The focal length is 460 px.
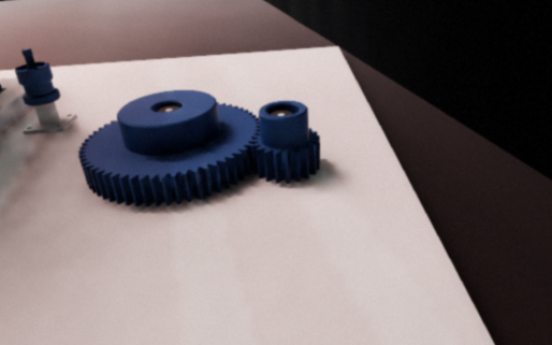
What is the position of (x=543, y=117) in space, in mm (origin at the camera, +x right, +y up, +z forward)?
(358, 73, 607)

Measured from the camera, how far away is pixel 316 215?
0.127 metres

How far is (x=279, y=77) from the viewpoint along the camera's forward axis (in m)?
0.238

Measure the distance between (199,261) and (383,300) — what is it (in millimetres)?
45

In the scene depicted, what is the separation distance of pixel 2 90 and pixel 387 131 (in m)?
0.184

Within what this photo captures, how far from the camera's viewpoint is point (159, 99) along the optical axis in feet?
0.527

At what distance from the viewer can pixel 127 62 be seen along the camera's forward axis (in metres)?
0.286

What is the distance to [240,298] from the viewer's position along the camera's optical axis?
0.334 ft

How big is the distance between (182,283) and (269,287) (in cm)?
2.1

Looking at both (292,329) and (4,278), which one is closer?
(292,329)

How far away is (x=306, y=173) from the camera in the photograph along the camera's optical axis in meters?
0.144

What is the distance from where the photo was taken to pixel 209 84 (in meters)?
0.237

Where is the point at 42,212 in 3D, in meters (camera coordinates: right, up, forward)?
(-0.071, -0.012, 0.139)

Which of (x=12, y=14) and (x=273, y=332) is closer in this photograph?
(x=273, y=332)

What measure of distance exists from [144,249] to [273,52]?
7.62 inches

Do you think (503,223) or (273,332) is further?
(503,223)

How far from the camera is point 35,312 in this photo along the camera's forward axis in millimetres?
103

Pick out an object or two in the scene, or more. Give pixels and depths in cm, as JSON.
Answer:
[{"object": "small blue gear", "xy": [296, 147], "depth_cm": 14.1}, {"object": "blue stepped cylinder", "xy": [42, 88], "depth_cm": 18.9}]
